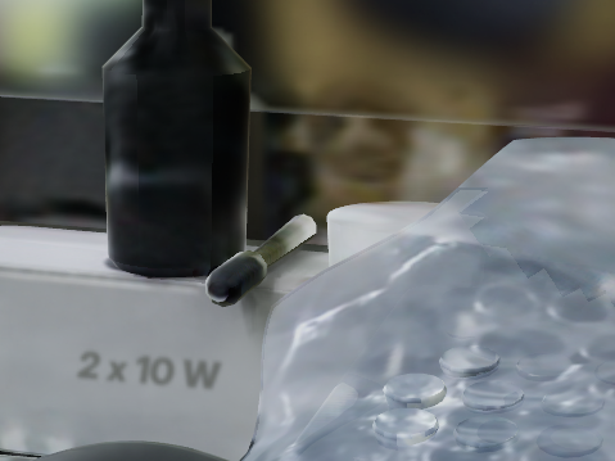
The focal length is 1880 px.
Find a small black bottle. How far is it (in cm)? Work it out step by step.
Pixel: (153, 136)
Opposite edges: (104, 127), (248, 127)
Apparent size = 248 - 104 = 144 px
Physical size ~ 4.1 cm
Depth = focal length * physical size / apparent size = 1880 * 4.1 / 144 = 53.5 cm
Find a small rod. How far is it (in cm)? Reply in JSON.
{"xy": [302, 230], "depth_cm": 56.7}
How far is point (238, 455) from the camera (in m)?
0.534
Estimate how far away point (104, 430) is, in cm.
54.5
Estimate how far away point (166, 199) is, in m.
0.527
